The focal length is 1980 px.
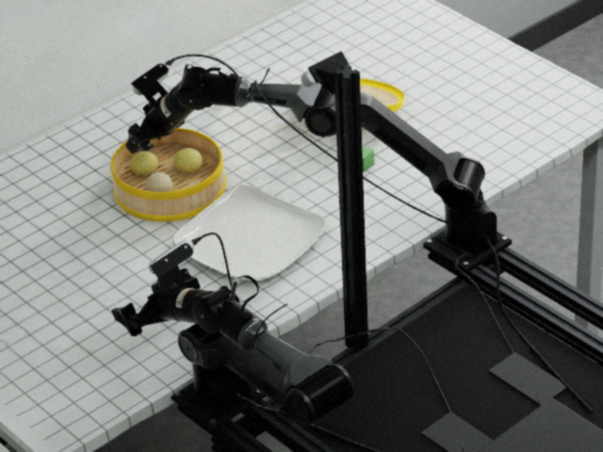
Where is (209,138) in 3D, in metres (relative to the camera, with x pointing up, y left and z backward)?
(0.170, 0.180, -3.871)

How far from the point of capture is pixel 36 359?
3482 mm

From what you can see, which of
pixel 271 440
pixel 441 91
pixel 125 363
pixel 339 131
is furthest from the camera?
pixel 271 440

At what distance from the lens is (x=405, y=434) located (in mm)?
3345

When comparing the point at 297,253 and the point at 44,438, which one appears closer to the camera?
the point at 44,438

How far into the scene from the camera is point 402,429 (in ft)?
11.006

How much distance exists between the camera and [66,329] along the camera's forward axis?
3.543 metres

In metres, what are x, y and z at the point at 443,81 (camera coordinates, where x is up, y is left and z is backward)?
(0.300, -0.294, -4.107)

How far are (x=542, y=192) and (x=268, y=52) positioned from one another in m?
1.090

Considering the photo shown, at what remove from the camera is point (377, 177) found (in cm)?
385.6

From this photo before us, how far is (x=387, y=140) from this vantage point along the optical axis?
3.578 m

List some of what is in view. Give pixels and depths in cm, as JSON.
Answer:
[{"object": "yellow steamed bun", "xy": [186, 156], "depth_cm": 383.4}]

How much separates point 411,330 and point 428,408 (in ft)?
0.666

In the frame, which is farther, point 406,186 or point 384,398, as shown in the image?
point 406,186

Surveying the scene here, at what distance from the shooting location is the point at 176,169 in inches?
152.01

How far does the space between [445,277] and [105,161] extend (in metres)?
1.147

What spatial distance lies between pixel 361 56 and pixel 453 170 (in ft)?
2.234

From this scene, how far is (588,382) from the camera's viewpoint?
3.425 m
